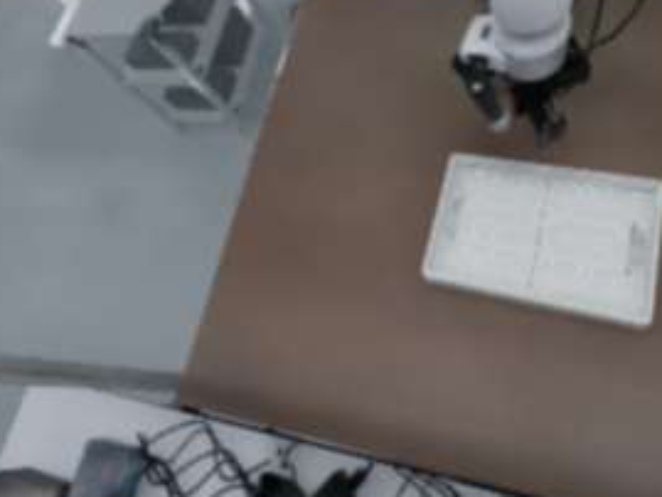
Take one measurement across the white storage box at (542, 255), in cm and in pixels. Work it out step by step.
Physical size ≈ 29.4 cm
Edge pixels: (534, 306), (558, 167)
Size in the image = √((558 - 534)² + (306 - 167)²) = 141 px
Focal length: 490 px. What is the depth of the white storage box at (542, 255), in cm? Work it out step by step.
Distance = focal length × physical size / size in the image = 490 × 29.4 / 141 = 102.2 cm
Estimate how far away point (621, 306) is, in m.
0.893
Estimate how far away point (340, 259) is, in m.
1.104
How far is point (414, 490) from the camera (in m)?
0.893
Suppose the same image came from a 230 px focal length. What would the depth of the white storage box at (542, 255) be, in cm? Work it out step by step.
Distance = focal length × physical size / size in the image = 230 × 29.4 / 141 = 48.0 cm
